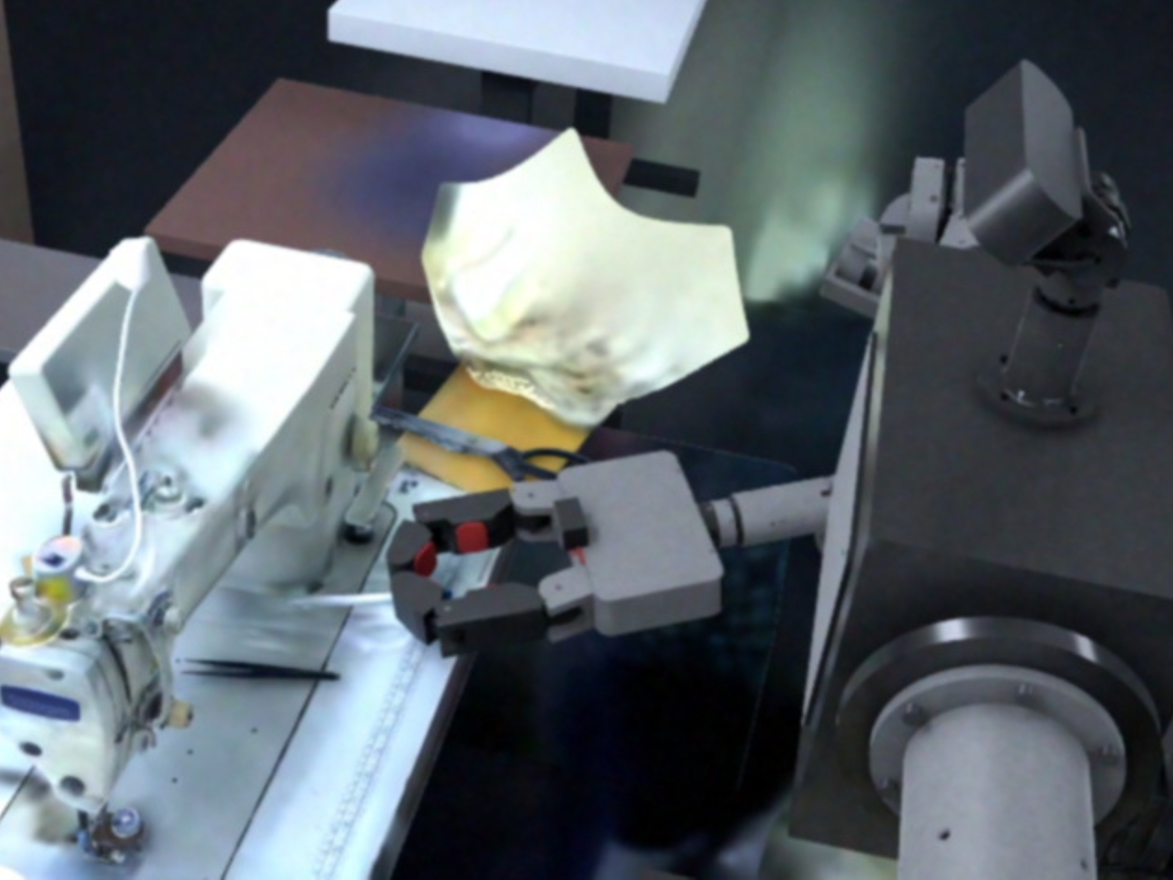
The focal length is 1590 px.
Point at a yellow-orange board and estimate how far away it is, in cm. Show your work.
Location: (519, 423)
Opposite edges: (435, 392), (592, 434)
Apparent span = √((592 − 435)² + (434 − 392)²) = 163 px
Actual span ≈ 17.3 cm
Depth = focal length × actual span / apparent span = 1590 × 17.3 / 163 = 168.8 cm
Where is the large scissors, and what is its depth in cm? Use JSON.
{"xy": [499, 451], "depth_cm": 160.1}
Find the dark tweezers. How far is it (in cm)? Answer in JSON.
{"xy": [257, 668], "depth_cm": 134.2}
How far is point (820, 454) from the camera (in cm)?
293.8
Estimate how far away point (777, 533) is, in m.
1.422
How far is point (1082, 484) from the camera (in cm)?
86.7
